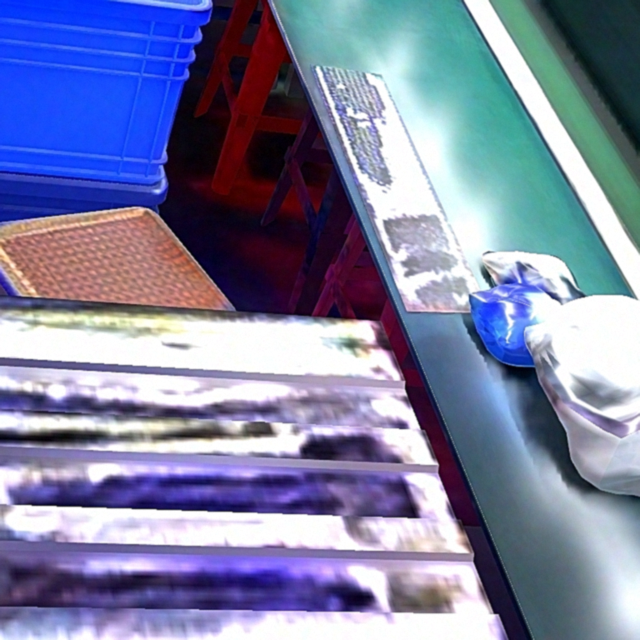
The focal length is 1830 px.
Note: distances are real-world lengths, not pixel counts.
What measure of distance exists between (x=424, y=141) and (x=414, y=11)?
1.439ft

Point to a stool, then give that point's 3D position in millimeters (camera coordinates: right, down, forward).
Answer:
(334, 217), at (28, -195, 3464)

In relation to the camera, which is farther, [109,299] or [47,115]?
[47,115]

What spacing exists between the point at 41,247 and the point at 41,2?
454 mm

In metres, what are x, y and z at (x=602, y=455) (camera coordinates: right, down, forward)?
(0.318, 0.153, 2.063)

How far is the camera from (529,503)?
6.754 ft

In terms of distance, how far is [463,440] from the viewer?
6.969 feet

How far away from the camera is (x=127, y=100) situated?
9.972ft

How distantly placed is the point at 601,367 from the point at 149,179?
120.8cm

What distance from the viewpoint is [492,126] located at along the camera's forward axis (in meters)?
2.783

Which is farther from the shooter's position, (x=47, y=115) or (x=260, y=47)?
(x=260, y=47)

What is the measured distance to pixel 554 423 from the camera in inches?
86.44

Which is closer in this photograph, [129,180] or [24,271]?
[24,271]

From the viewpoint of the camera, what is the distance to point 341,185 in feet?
11.263

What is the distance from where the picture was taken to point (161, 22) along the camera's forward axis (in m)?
2.959

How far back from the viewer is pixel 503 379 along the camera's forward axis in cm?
224.4

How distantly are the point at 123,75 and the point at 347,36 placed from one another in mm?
378

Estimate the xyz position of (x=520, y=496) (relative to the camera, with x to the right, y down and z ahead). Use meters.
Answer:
(0.226, 0.199, 2.066)
